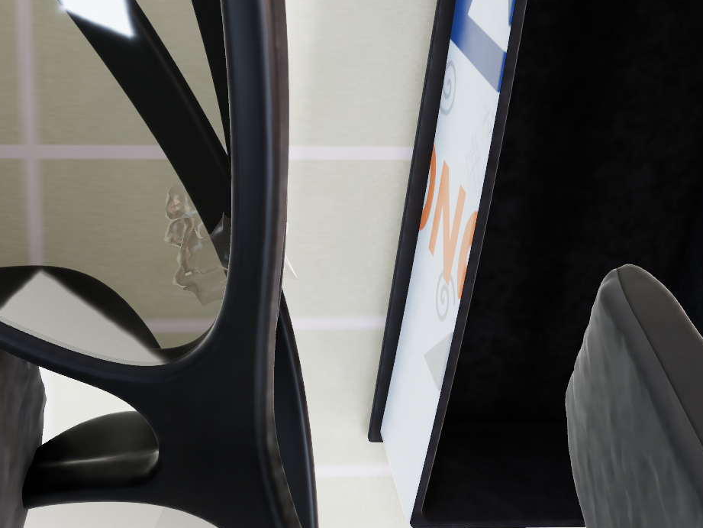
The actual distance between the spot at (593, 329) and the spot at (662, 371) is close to 1.5 cm.
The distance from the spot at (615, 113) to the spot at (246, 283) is 15.8 cm.
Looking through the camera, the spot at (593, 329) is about 11.6 cm away.
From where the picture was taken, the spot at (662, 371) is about 10.2 cm away.
